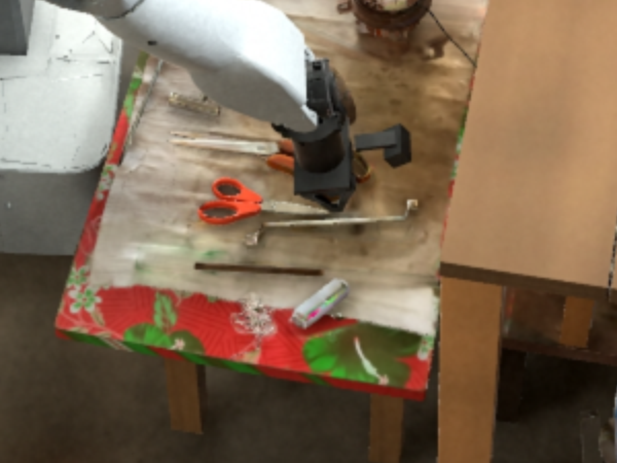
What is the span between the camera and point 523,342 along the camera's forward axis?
9.201 ft

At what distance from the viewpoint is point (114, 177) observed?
2.834m

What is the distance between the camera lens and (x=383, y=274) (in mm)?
2750

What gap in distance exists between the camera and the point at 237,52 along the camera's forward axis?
7.950 feet

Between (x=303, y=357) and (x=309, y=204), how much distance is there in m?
0.217

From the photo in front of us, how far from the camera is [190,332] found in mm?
2706

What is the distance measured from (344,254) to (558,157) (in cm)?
54.0

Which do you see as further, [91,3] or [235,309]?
[235,309]

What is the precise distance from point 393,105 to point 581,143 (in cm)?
63.4

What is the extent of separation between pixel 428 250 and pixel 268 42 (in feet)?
1.406

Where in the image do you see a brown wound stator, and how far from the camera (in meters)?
(387, 17), 2.906 meters

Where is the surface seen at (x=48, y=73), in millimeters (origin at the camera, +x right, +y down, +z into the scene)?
(-339, -207, 3013)

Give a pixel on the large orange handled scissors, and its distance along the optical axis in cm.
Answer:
[264,151], 284.6 cm

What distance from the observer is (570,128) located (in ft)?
7.539

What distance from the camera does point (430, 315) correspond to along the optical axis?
2.717 m

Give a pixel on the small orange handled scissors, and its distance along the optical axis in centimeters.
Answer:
(253, 206), 279.4 centimeters

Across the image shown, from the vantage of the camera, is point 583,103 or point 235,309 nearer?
point 583,103

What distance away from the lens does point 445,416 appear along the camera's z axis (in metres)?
2.597

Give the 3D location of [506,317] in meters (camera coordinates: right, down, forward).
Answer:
(0.243, 0.106, 2.820)

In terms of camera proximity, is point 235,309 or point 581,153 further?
point 235,309
